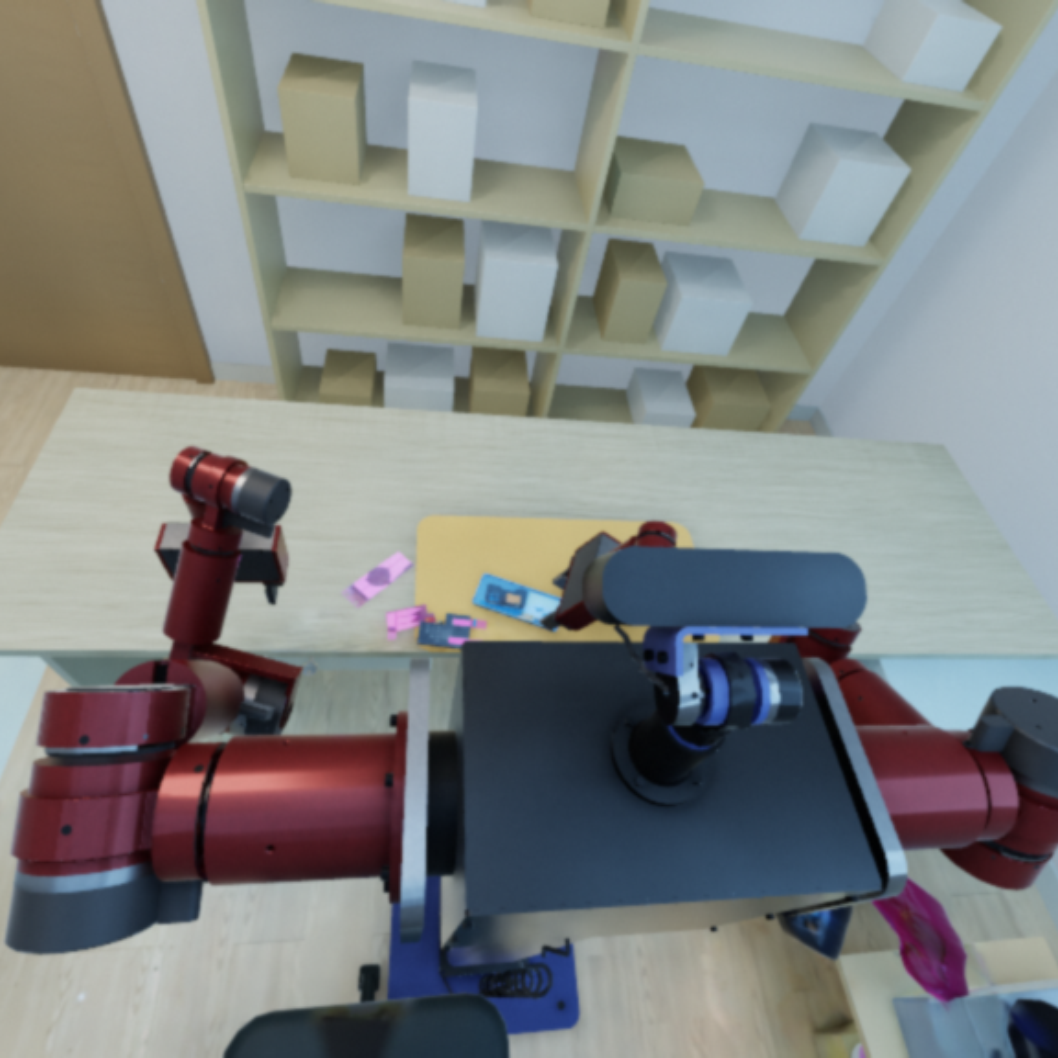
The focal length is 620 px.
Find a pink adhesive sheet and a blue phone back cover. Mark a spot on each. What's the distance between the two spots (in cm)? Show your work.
Pink adhesive sheet: at (371, 583), depth ≈ 113.4 cm
Blue phone back cover: at (531, 616), depth ≈ 113.8 cm
Gap in the image plane ≈ 29.9 cm
Depth gap = 113.8 − 113.4 = 0.4 cm
Straight-line distance = √(gap in the image plane² + depth gap²) = √(29.9² + 0.4²) = 29.9 cm
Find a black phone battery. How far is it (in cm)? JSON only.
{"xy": [454, 621], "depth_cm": 110.5}
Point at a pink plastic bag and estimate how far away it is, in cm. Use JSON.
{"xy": [934, 968], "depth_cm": 107.4}
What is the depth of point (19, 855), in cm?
42.2
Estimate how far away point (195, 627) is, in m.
0.723
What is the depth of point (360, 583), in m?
1.131
